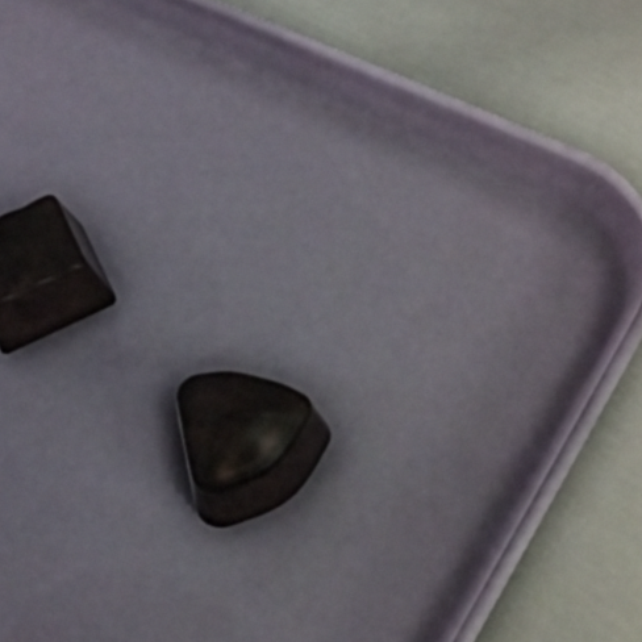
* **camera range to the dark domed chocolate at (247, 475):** 20.4 cm
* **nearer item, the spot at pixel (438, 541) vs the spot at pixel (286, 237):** the spot at pixel (438, 541)
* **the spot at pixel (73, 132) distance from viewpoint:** 26.8 cm
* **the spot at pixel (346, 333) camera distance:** 23.4 cm
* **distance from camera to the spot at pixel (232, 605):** 20.8 cm
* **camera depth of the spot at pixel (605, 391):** 20.8 cm
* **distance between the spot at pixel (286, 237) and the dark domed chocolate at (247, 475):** 6.5 cm
